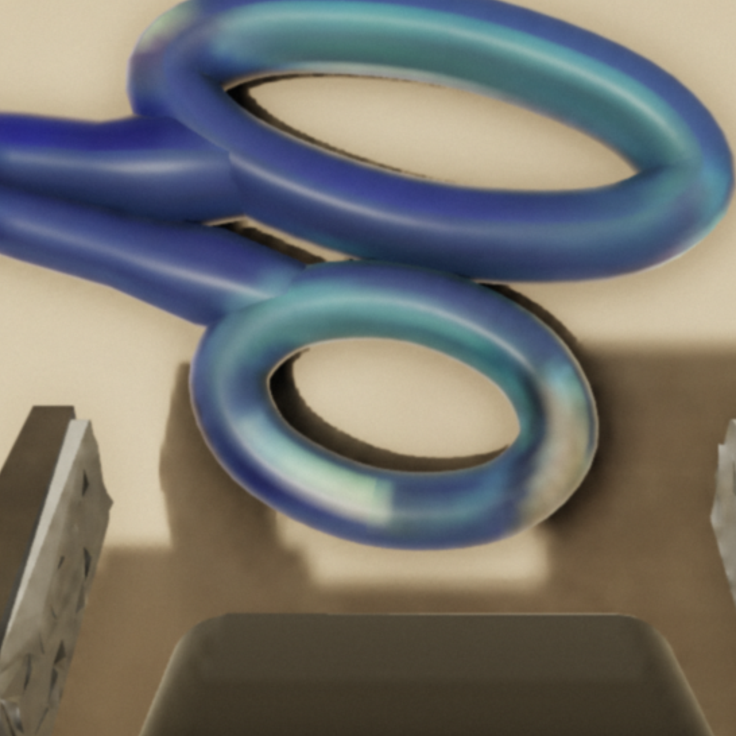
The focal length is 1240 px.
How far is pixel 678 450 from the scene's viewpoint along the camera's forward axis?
169 mm

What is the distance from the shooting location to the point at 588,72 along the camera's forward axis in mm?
161

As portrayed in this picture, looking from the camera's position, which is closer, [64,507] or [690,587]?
[64,507]

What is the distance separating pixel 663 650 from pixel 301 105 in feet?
0.436

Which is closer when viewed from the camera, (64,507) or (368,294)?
(64,507)

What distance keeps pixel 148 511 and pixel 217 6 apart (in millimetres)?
68

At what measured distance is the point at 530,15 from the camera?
0.533 feet

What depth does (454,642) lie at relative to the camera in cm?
5.5

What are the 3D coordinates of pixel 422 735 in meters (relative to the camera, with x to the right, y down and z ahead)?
(0.002, 0.014, 0.047)

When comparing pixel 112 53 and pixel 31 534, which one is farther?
pixel 112 53

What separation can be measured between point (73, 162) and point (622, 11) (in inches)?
3.13

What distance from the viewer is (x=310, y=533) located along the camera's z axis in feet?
0.555

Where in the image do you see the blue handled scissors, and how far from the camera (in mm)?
(166, 258), 159 mm

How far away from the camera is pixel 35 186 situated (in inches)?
6.42

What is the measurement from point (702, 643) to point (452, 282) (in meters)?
0.060

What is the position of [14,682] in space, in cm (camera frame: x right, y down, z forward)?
(-3.0, 2.7, 10.7)

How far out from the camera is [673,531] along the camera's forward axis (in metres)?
0.168

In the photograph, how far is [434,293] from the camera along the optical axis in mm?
158
